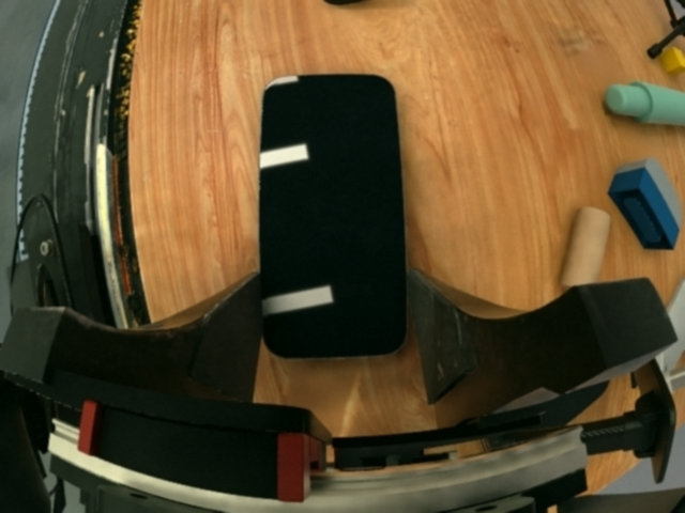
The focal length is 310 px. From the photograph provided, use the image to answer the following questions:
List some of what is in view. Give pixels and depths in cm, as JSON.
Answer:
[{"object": "mint green tube", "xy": [627, 100], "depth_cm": 12.6}, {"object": "phone", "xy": [343, 243], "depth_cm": 14.1}, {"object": "small wooden cylinder", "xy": [585, 222], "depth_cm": 13.9}]

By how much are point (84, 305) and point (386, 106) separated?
8.40 inches

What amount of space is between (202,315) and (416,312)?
0.088 meters

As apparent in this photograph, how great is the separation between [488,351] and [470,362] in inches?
0.46

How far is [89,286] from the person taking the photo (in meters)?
0.144

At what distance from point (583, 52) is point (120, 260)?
0.377 meters

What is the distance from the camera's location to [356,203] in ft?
0.464

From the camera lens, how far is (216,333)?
9.0cm

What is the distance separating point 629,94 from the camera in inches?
4.91

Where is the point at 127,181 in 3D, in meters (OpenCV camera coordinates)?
(-0.143, -0.050, 0.164)

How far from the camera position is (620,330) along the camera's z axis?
2.8 centimetres

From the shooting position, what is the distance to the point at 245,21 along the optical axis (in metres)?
0.152

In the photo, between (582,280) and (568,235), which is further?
(568,235)

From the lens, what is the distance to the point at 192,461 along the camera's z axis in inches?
1.04

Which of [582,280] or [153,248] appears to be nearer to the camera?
[582,280]

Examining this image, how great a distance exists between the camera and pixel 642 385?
106mm

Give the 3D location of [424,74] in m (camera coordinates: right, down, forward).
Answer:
(0.048, -0.107, 0.153)
